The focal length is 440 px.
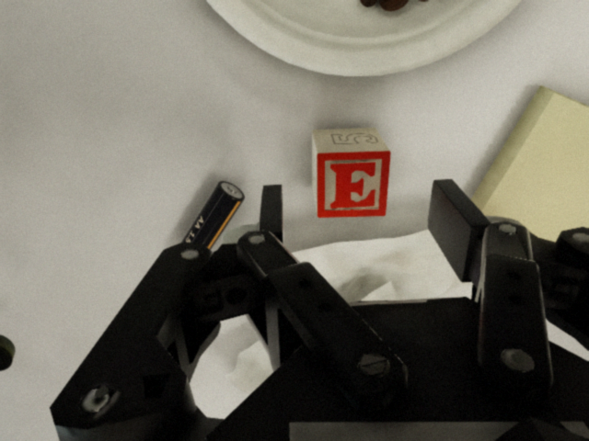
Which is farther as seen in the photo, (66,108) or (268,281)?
(66,108)

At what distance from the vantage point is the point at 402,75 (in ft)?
0.63

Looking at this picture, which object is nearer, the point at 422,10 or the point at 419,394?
the point at 419,394

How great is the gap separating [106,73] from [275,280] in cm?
13.8

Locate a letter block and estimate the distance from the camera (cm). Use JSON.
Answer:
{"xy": [347, 192], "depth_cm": 18.2}

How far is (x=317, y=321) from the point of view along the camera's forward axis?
8.8 cm

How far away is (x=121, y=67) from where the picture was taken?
0.19m

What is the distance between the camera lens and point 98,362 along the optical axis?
0.09 metres

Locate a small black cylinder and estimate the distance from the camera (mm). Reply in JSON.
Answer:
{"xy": [212, 211], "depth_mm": 203}

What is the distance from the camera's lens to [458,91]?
0.639 feet

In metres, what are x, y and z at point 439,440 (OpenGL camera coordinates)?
(0.023, -0.035, -0.070)

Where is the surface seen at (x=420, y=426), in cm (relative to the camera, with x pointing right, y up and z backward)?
(2.1, -3.4, -7.2)

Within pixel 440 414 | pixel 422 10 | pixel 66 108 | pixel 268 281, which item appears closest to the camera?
pixel 440 414

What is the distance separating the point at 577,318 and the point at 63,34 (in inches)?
8.28

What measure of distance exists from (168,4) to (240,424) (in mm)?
162

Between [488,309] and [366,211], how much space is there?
99 millimetres

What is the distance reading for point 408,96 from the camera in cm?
19.5

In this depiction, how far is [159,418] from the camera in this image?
76 mm

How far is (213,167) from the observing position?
0.21 meters
